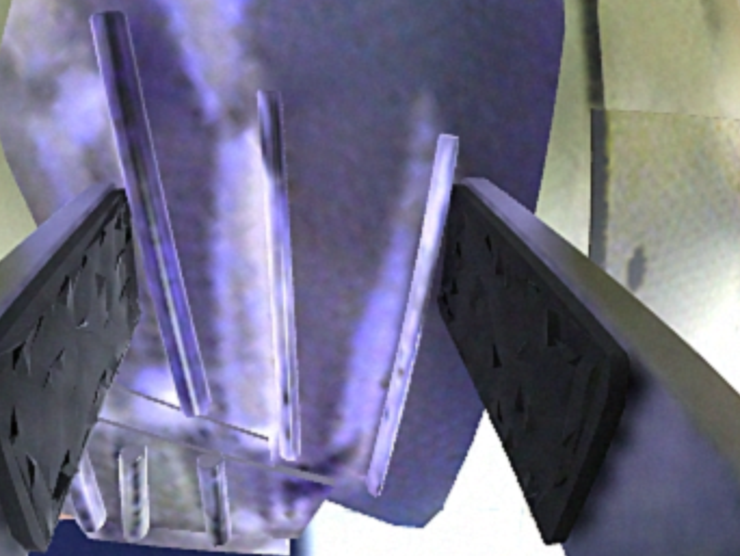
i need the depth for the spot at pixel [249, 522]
11.0 cm
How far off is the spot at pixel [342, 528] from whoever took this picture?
16.9 cm
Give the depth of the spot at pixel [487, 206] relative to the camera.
8.1 cm
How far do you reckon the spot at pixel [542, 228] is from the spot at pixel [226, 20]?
5.3 cm
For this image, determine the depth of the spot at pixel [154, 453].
10.1 cm
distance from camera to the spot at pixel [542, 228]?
7.2 cm
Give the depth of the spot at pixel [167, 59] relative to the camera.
8.1 cm
